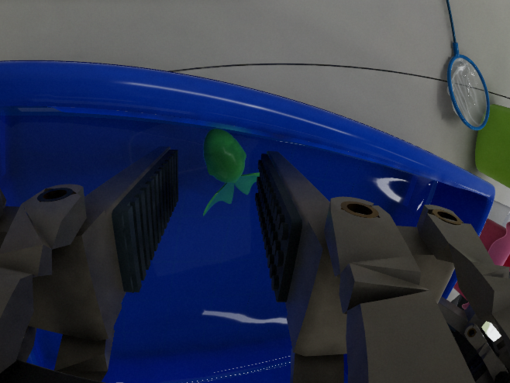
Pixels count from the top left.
- Compute the distance between the fingertips and the blue fish net. In inches, please. Return JSON.
- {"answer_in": 11.1}
- Determine, in the wrist camera frame, whether the TCP must shift up or down to point straight at the spot at pixel (275,68). Return JSON.
- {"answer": "up"}
- Estimate the sideways and vertical offset of the green toy fish seen at (228,150) from the gripper's line of sight. In inches, please. Return JSON. Positive means right and up.
- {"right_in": 0.1, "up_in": 0.3}
- Approach-axis distance from fingertips to the green toy fish seen at (228,150), please. In inches, please. Return JSON.
- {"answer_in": 0.5}
- To line the hand up with the spot at pixel (359,50), how far left or right, and how far up or down? In inches, please. Return JSON. Count right and up as positive.
- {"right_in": 3.4, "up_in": 2.5}
- Figure out whether the spot at pixel (275,68) lies left or right of the hand. Return JSON.
- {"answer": "right"}
- What is the depth value of the spot at pixel (21,48)? In inches, please. Return JSON.
- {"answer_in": 3.7}
- The spot at pixel (359,50): still ahead of the fingertips after they advance 2.2 inches in the direction they face? Return JSON.
- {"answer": true}
